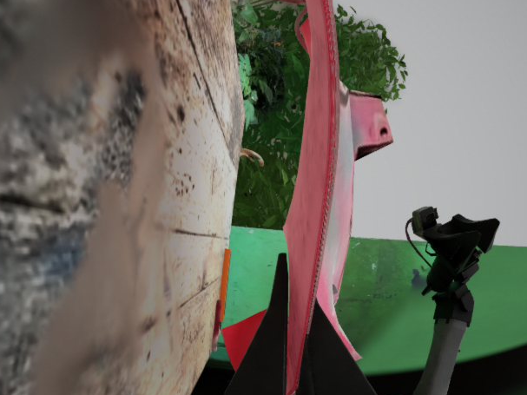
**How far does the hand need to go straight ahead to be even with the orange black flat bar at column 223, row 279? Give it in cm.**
Close to 21.4 centimetres.

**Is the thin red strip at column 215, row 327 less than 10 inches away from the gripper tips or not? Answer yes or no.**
No.

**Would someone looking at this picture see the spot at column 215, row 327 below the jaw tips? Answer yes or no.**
Yes.

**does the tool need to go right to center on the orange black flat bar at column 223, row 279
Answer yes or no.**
No.

